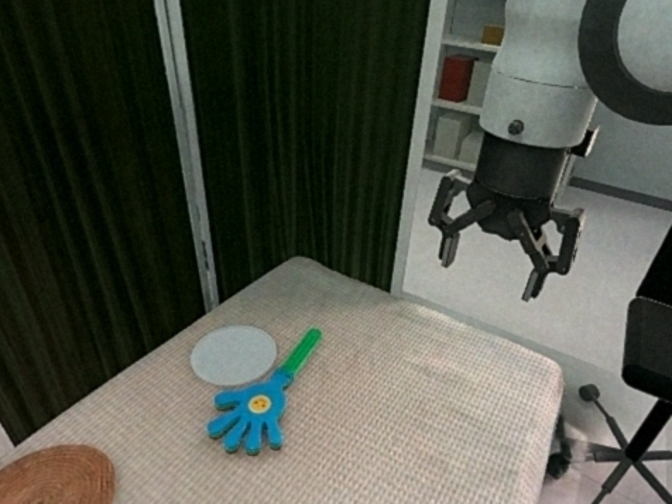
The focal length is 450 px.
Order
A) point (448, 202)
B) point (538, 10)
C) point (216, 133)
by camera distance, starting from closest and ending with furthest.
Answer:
1. point (538, 10)
2. point (448, 202)
3. point (216, 133)

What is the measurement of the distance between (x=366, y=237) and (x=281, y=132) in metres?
0.399

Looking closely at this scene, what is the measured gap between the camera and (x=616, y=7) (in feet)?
0.721

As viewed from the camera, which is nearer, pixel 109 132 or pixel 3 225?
pixel 3 225

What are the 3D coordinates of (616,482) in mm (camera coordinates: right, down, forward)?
(851, 698, 1268)

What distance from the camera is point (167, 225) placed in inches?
37.13

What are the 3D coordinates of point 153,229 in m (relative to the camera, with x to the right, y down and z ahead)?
(-0.356, -0.042, 0.914)

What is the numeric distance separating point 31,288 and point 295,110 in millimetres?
585

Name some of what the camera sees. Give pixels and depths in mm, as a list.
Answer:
- flat round disc (213, 363): 780 mm

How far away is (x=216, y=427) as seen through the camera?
65.0 cm

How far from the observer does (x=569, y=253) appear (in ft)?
1.289

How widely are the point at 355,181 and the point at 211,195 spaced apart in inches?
14.00

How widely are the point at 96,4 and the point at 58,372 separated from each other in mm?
605

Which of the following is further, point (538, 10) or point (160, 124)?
point (160, 124)

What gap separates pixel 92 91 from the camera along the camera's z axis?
73.0 centimetres

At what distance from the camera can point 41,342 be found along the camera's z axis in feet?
2.545

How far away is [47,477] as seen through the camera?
1.954 ft

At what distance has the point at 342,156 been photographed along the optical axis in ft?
3.563
